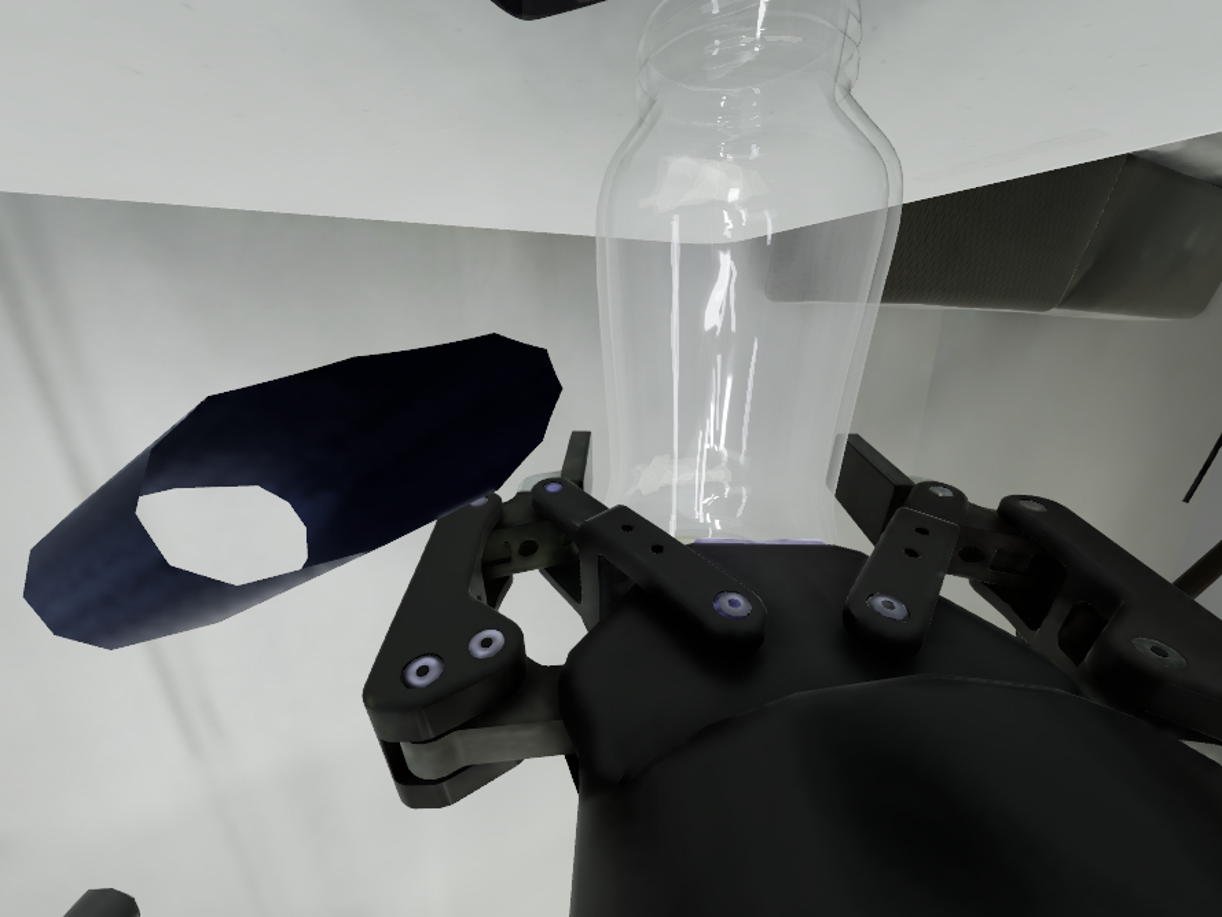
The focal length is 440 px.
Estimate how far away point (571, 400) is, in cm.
69.5
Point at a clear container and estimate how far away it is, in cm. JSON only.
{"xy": [741, 120], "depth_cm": 9.7}
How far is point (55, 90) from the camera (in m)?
0.154
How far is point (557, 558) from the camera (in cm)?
11.8
